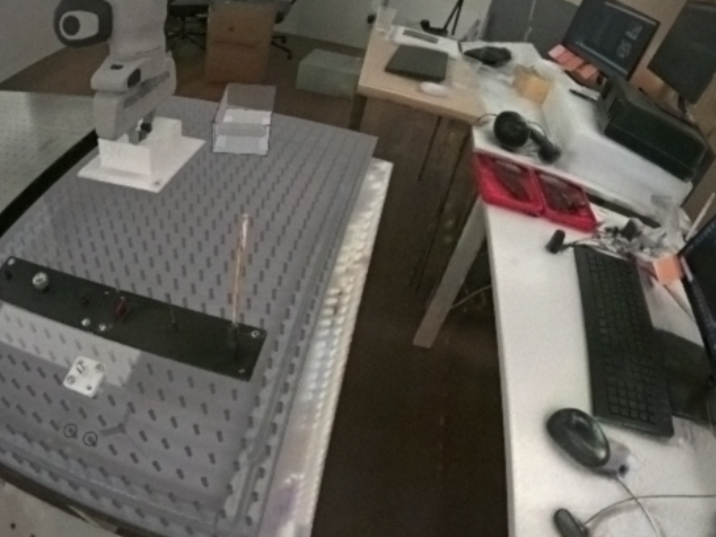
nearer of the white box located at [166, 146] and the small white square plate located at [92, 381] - The small white square plate
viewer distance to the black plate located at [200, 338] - 18.5 inches
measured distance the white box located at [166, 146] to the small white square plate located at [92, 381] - 17.0 inches
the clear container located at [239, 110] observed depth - 34.8 inches
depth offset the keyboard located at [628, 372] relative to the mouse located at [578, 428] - 4.8 inches
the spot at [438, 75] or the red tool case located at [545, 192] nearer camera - The red tool case located at [545, 192]
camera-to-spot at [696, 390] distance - 24.2 inches
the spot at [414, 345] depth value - 59.4 inches
